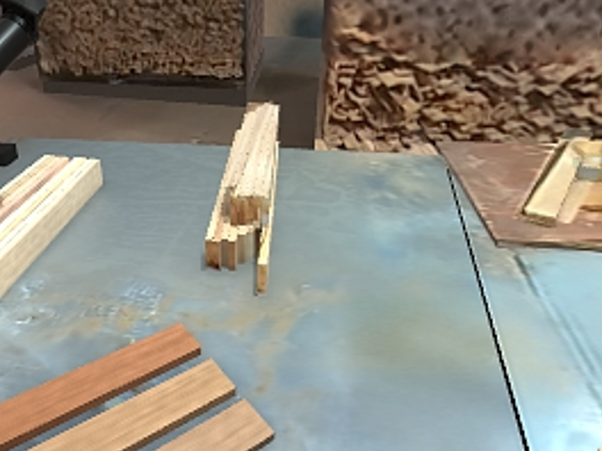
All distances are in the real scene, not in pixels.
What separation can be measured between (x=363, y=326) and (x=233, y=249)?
0.825 ft

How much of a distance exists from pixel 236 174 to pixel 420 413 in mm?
513

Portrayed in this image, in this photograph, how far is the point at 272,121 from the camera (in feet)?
4.130

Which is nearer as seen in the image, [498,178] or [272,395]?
[272,395]

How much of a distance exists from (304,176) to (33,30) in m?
0.677

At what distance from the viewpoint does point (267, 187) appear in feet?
3.189

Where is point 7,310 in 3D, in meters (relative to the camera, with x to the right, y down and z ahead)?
(-0.466, 0.133, 0.838)

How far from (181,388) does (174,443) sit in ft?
0.256

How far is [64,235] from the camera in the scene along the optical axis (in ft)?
3.361

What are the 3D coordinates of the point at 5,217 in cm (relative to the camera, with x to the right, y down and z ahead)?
(-55.7, -1.6, 97.5)

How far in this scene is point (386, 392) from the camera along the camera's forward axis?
0.760 meters

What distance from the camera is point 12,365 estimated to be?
29.41 inches

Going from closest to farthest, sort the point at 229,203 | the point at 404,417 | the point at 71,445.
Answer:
the point at 71,445
the point at 404,417
the point at 229,203

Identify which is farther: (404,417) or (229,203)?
(229,203)

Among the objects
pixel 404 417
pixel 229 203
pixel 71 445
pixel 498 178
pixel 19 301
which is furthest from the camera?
pixel 498 178

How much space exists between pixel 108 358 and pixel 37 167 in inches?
22.84

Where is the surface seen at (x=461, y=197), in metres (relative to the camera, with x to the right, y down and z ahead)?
(0.354, -0.070, 1.249)

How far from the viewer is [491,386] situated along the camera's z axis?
0.784 m

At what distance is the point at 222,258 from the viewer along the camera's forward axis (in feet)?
3.144

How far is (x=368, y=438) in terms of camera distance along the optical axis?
2.291 ft

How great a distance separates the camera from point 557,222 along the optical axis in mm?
1146

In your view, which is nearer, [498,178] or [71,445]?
[71,445]

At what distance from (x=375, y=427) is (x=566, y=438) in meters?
0.230
